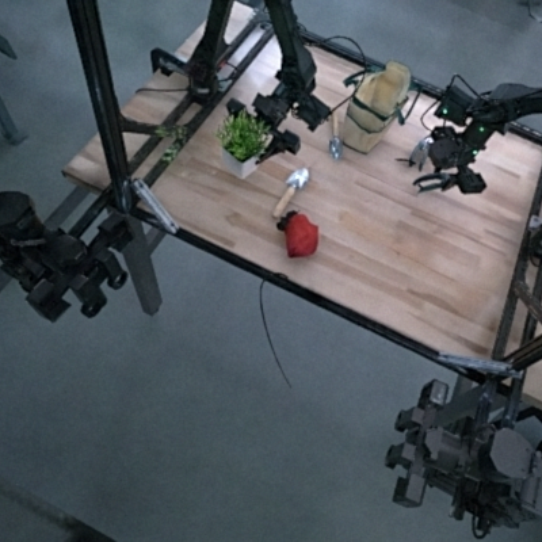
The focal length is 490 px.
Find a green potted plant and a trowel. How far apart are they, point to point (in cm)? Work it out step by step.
Green potted plant: at (236, 155), depth ≈ 101.4 cm
Trowel: at (298, 182), depth ≈ 118.2 cm
Gap across the image ≈ 12.8 cm
Depth gap = 118.2 - 101.4 = 16.8 cm
Straight-line distance = sqrt(gap across the image^2 + depth gap^2) = sqrt(12.8^2 + 16.8^2) = 21.1 cm
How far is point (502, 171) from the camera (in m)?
1.312
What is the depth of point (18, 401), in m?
1.681
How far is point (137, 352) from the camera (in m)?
1.819
